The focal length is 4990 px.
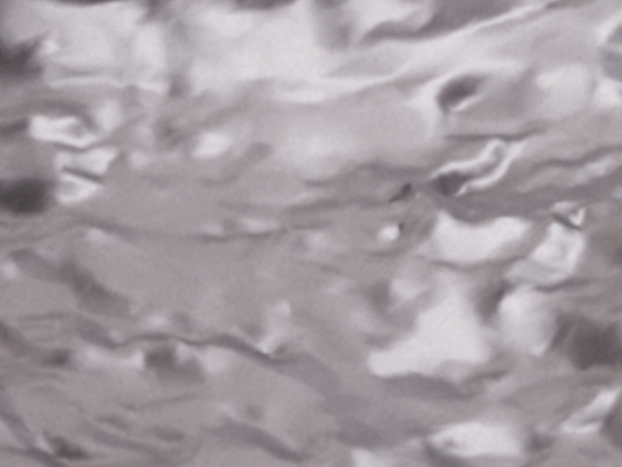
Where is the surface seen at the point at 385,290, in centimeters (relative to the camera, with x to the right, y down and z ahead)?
(0.9, 0.7, 60.5)

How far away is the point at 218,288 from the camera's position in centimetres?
60.9

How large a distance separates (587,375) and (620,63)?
0.248 ft

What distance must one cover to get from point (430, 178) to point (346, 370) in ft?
0.149

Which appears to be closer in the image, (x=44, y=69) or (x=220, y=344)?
(x=220, y=344)

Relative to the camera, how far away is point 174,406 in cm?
58.6

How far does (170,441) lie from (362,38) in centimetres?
9.2

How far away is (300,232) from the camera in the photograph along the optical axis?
617 mm

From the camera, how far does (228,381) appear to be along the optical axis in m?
0.590

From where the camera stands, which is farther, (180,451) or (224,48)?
(224,48)

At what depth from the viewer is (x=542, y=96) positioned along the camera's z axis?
2.124ft

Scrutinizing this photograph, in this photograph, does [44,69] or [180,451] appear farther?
[44,69]

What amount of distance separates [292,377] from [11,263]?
46 mm

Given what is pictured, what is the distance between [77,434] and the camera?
58.2 centimetres

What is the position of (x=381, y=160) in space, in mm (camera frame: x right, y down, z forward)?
(9, -9, 637)

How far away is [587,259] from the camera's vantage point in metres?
0.611

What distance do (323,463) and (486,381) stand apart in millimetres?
27

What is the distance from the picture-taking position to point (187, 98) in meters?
0.648

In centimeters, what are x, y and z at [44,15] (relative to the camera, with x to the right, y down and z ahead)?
(-3.5, -2.9, 65.7)

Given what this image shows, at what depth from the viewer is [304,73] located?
651 mm

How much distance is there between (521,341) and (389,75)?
0.065m
